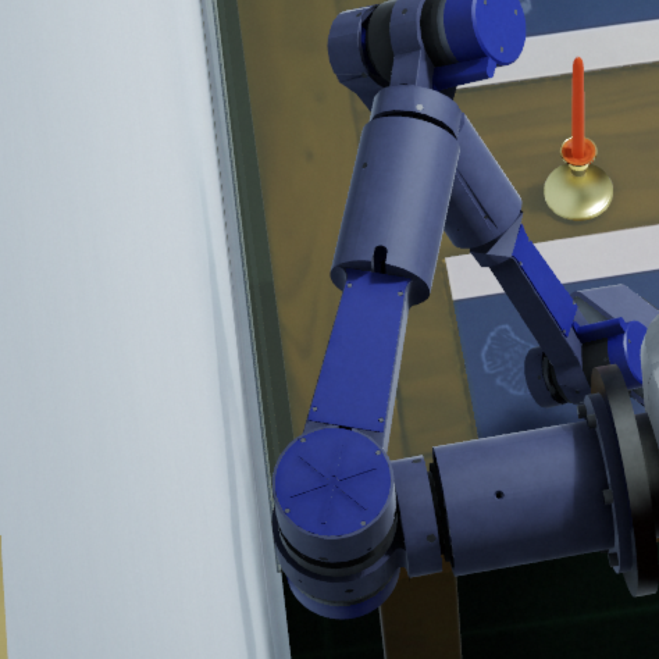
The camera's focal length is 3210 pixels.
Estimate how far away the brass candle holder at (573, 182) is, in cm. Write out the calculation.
Real size ≈ 6.1 cm
Edges: (556, 169), (613, 194)
Apparent size = √((613 − 556)² + (194 − 169)²) = 62 px
Depth = focal length × real size ÷ apparent size = 3210 × 6.1 ÷ 62 = 315.8 cm
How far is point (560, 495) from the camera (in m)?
2.26
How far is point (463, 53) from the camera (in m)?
2.36
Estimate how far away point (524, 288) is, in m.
2.54
